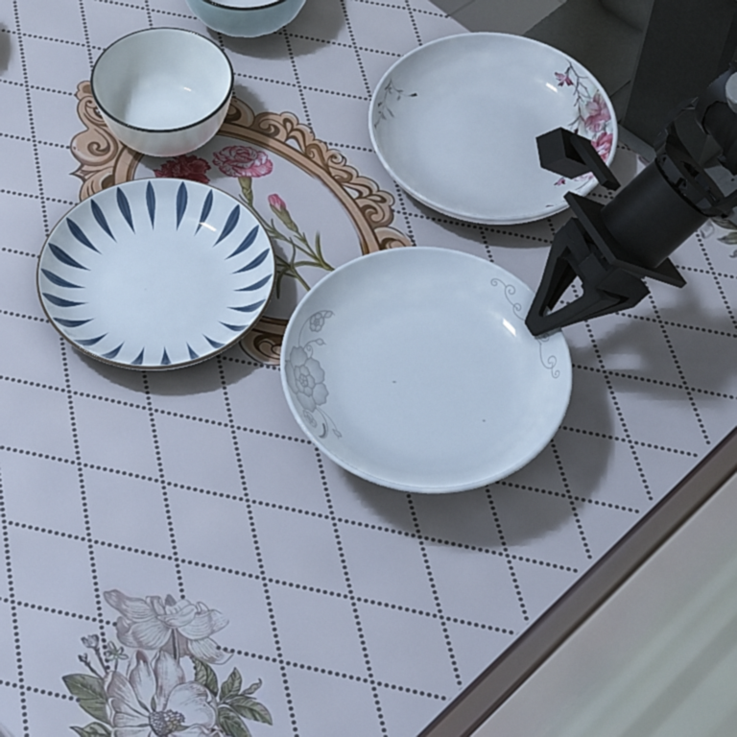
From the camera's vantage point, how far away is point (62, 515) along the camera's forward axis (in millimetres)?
1116

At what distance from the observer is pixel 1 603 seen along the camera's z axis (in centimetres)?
107.7

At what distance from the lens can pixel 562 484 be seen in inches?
45.01

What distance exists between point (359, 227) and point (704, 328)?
11.35 inches

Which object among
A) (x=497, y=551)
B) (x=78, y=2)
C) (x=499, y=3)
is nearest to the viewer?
(x=497, y=551)

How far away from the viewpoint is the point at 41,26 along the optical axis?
4.528 feet

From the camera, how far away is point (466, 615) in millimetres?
1084

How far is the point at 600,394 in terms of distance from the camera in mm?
1188

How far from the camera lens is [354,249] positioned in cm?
125.5

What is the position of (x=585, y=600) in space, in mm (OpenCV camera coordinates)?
(153, 163, 1093)

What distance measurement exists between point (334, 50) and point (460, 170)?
17.7 centimetres

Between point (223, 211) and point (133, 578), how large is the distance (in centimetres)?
31.8

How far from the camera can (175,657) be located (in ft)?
3.475

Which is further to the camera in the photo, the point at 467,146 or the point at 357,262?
the point at 467,146

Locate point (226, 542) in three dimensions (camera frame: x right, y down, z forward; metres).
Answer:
(-0.101, 0.124, 1.108)

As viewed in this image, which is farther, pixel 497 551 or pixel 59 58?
pixel 59 58

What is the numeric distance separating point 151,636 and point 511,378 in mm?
319
